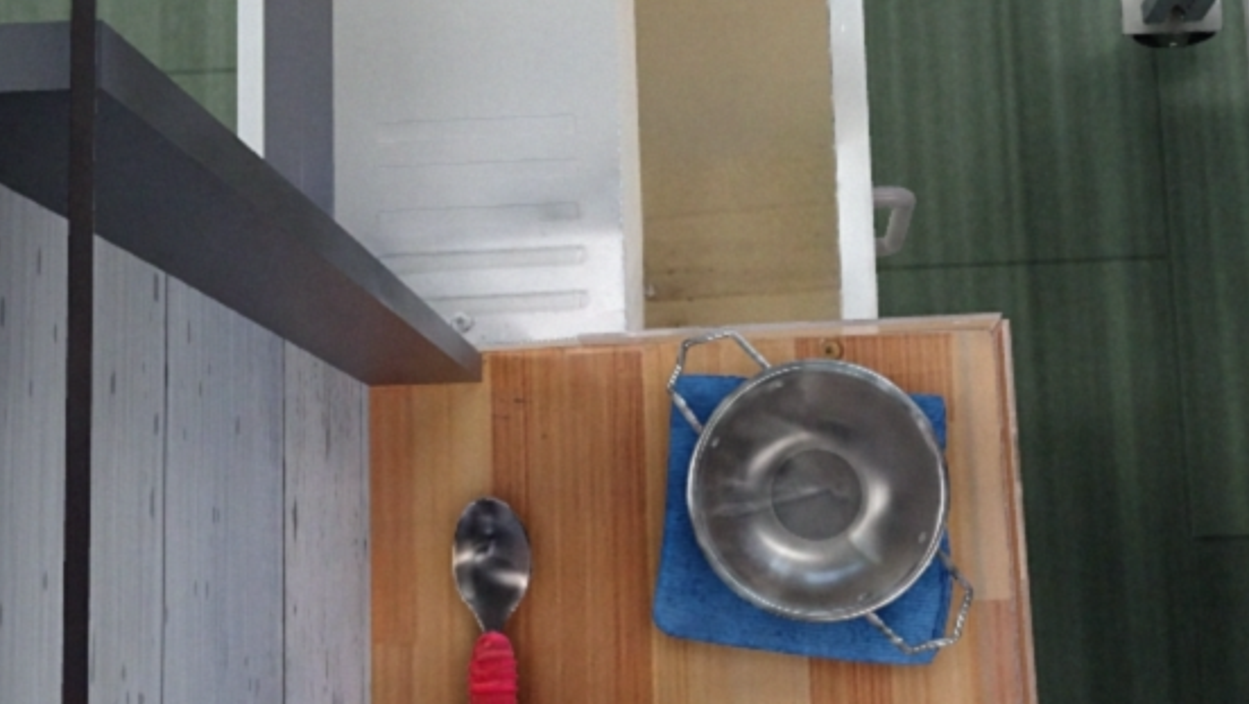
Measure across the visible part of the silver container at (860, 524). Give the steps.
Actual size ≈ 9.7 cm
Edge pixels: (782, 617), (856, 364)
Size in the image = sqrt((856 - 782)^2 + (617 - 364)^2) = 264 px
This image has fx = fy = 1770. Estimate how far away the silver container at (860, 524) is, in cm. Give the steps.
Distance from the camera = focal length * actual size / size in the image = 1770 * 9.7 / 264 = 65.0 cm
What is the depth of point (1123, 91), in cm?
124.7
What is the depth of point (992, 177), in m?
1.239
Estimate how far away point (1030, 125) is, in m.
1.244
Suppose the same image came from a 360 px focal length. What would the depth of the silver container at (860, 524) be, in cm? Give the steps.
Distance from the camera = focal length * actual size / size in the image = 360 * 9.7 / 264 = 13.2 cm
